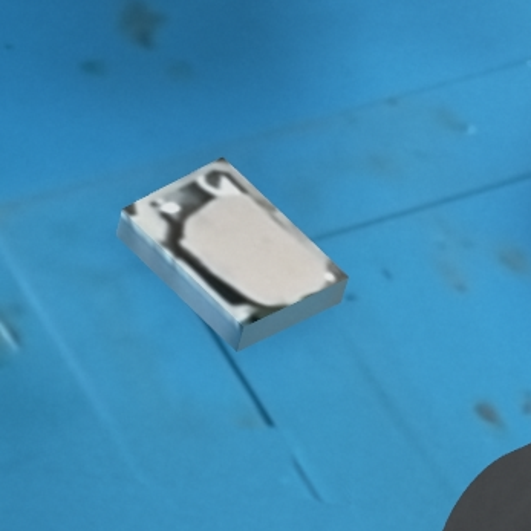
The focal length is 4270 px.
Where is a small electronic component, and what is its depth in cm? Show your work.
Position in the image: (230, 265)
Opposite edges: (160, 188), (300, 321)
Span in the image = sqrt((300 - 160)**2 + (321 - 188)**2) = 193 px
Real span ~ 2.9 cm
Depth = focal length * real span / span in the image = 4270 * 2.9 / 193 = 64.2 cm
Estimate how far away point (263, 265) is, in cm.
61.8
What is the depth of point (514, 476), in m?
0.508
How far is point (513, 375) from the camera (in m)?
0.623
